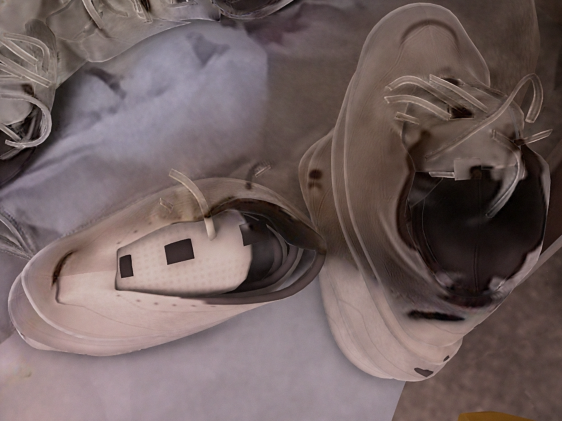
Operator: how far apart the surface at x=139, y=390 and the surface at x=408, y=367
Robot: around 23.1 cm
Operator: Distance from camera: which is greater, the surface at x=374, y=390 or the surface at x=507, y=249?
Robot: the surface at x=374, y=390
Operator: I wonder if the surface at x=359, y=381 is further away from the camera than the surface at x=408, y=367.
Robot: yep
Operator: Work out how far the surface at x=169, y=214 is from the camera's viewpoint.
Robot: around 49.8 cm
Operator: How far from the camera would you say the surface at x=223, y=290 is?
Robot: around 49.8 cm
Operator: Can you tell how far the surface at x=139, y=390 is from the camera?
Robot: around 57.0 cm
